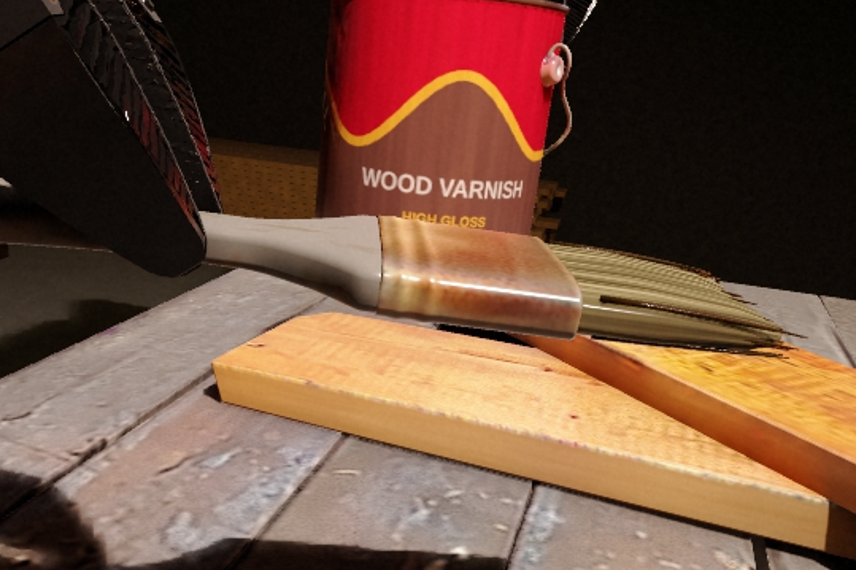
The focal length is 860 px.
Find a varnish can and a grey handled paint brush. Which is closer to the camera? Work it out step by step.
Varnish can: at (415, 91), depth ≈ 55.9 cm
Grey handled paint brush: at (688, 302), depth ≈ 17.4 cm
Compare the depths: 17.4 < 55.9
Answer: grey handled paint brush
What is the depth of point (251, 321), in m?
0.50
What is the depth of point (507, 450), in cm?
34.0
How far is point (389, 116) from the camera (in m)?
0.57
